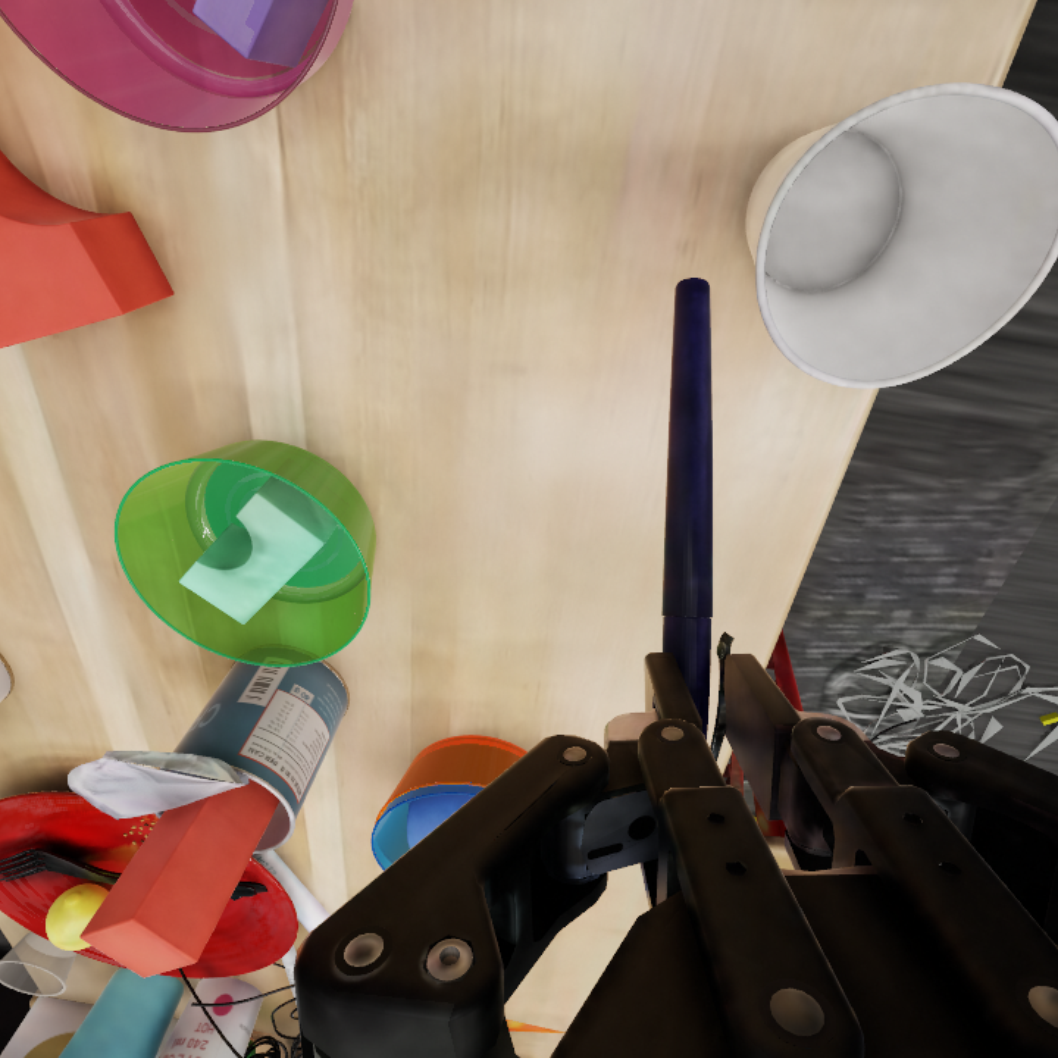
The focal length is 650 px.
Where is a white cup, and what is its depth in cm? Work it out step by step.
Pixel: (980, 199)
Edge pixels: (858, 110), (972, 349)
Size in the image = √((972 - 858)² + (349 - 110)²) = 265 px
Physical size ≈ 7.5 cm
Depth = focal length × physical size / size in the image = 650 × 7.5 / 265 = 18.4 cm
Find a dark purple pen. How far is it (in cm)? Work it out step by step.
Pixel: (689, 544)
Edge pixels: (686, 279), (686, 616)
Size in the image = 616 - 279 = 337 px
Physical size ≈ 8.9 cm
Depth = focal length × physical size / size in the image = 650 × 8.9 / 337 = 17.2 cm
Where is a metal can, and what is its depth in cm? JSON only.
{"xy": [241, 732], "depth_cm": 33.9}
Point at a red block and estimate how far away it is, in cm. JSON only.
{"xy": [50, 268], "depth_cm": 24.8}
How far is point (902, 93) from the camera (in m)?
0.160
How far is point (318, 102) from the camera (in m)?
0.245
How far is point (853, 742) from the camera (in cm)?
11.6
